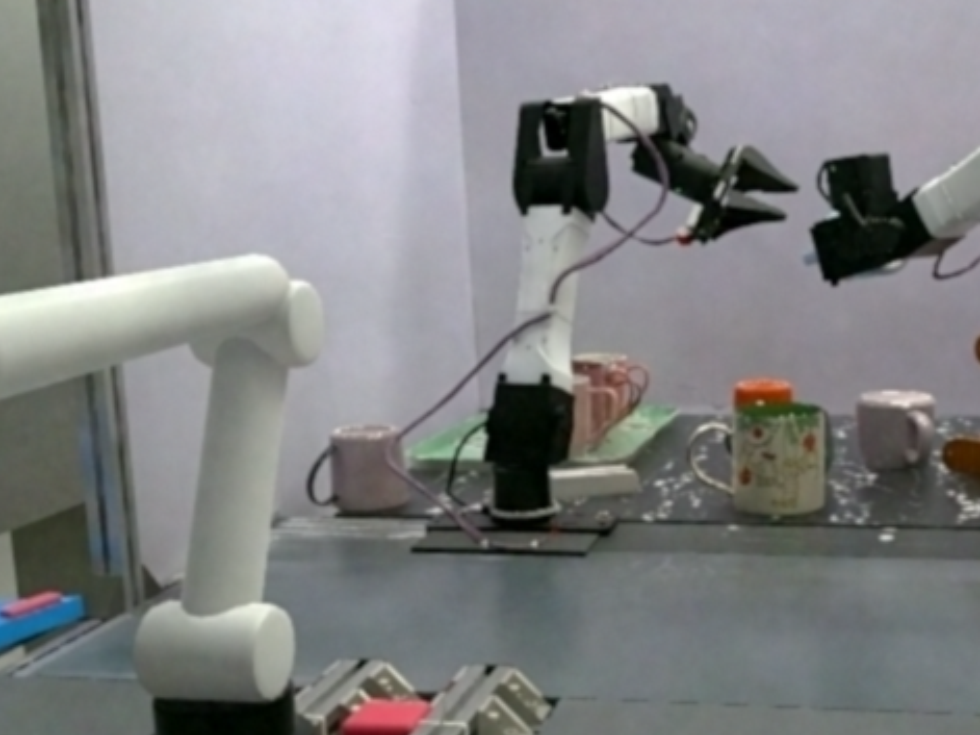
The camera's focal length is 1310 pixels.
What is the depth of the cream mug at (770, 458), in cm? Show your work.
Physical span ~ 15.4 cm
Edge pixels: (686, 458), (823, 458)
Apparent span = 823 - 686 = 137 px
Depth = focal length * physical span / apparent span = 1310 * 15.4 / 137 = 147.3 cm
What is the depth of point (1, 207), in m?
1.689
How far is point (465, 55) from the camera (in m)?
2.086
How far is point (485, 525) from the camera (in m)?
1.370
